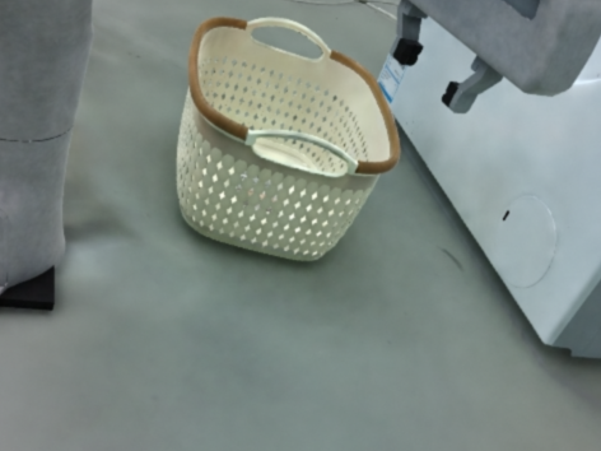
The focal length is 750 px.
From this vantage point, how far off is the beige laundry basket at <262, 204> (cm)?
Along the camera's viewing axis, the beige laundry basket at <262, 204> is 77 cm out.
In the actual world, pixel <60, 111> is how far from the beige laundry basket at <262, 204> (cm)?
A straight line from pixel <60, 111> to the beige laundry basket at <262, 204> would be 24 cm long.
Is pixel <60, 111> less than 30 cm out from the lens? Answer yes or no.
No
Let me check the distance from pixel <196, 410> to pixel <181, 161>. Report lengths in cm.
A straight line from pixel <196, 410> to pixel <181, 161> would be 29 cm long.
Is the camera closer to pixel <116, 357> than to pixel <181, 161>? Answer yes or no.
Yes
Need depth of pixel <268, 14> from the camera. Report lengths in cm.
Pixel <268, 14> lies at roughly 146 cm from the camera.
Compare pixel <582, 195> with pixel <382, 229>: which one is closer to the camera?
Comparing pixel <582, 195> and pixel <382, 229>, the smaller distance from the camera belongs to pixel <582, 195>.
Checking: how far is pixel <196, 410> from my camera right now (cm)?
The distance from the camera to pixel <196, 410> is 62 cm.
